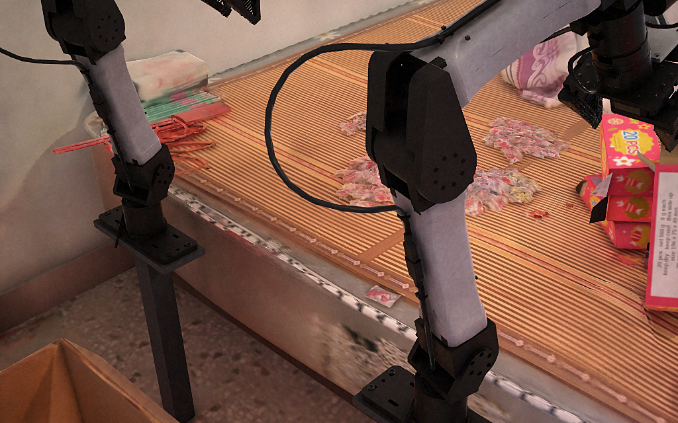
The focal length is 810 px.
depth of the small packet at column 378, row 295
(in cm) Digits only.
116

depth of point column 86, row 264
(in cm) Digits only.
189

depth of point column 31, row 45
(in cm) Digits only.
162

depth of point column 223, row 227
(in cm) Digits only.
134

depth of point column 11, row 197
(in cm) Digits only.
171

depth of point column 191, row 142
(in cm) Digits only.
159

